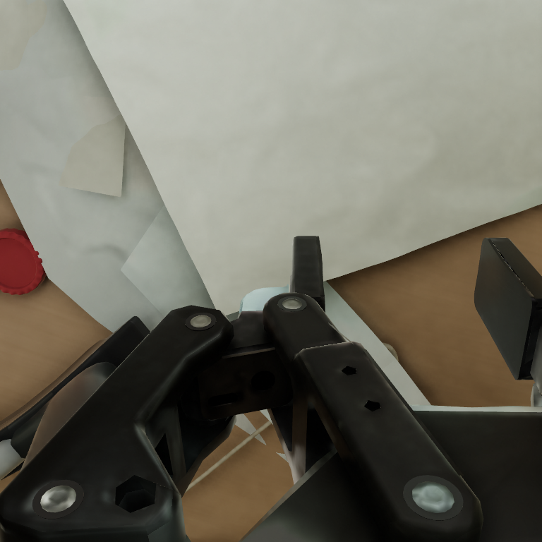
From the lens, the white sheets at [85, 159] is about 264mm away.
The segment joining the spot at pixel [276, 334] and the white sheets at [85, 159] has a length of 181mm.
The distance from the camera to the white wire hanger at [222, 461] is 311mm.
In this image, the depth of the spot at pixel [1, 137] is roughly 262mm.
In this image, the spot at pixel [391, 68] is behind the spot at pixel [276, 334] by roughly 108mm.
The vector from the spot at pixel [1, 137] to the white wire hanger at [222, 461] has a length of 187mm.
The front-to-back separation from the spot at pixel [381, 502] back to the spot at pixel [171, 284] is 211mm.
